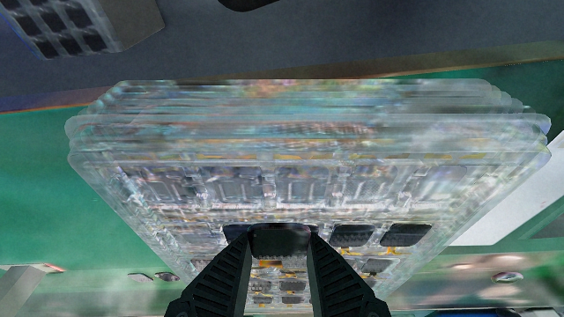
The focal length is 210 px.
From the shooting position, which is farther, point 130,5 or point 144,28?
point 144,28

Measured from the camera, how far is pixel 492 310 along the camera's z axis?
2.062 feet

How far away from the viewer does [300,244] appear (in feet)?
0.42

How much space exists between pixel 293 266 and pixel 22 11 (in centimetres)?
83.7

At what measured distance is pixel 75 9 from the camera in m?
0.51

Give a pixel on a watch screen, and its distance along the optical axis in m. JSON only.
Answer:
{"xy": [293, 241], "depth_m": 0.126}

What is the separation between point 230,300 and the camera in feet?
0.31

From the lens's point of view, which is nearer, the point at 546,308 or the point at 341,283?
the point at 341,283

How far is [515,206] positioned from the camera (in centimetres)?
26.4

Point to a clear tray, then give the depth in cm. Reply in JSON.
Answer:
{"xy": [122, 158], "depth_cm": 11.9}

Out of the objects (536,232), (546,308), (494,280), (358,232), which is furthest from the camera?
(546,308)

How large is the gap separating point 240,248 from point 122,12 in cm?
74.6

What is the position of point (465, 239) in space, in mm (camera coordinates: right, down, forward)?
(282, 125, 325)

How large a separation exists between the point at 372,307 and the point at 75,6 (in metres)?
0.79

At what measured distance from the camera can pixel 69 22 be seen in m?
0.52

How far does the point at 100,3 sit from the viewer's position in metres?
0.50

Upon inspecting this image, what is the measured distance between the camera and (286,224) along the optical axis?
116 mm

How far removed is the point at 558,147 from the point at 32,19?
983 millimetres

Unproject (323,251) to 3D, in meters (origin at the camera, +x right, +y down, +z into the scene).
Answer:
(0.023, 0.052, 0.119)
